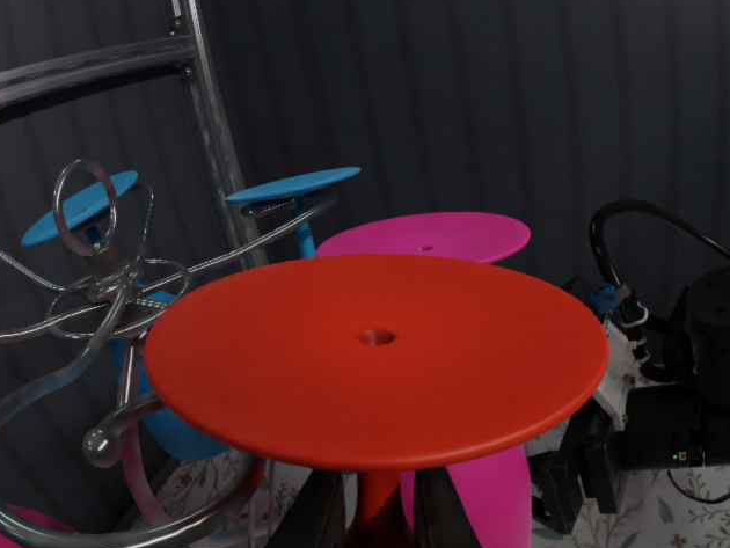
closer one (the metal wine glass rack at (x=101, y=256), the spot at pixel (x=21, y=428))	metal wine glass rack at (x=101, y=256)
Euclidean the metal wine glass rack at (x=101, y=256)–the spot at pixel (x=21, y=428) (meters)	0.368
the blue wine glass at (x=306, y=185) distance from viewpoint (meters)	0.216
the blue wine glass at (x=306, y=185) → the spot at pixel (x=410, y=129) length (meters)	0.335
depth offset the spot at pixel (x=335, y=35) relative to the spot at pixel (x=484, y=377) (meters)	0.432
the spot at pixel (x=260, y=472) depth value (meters)	0.067
the spot at pixel (x=29, y=251) distance from the spot at pixel (x=484, y=377) (meters)	0.472
dist the spot at pixel (x=335, y=35) to the spot at pixel (x=260, y=472) (meters)	0.522
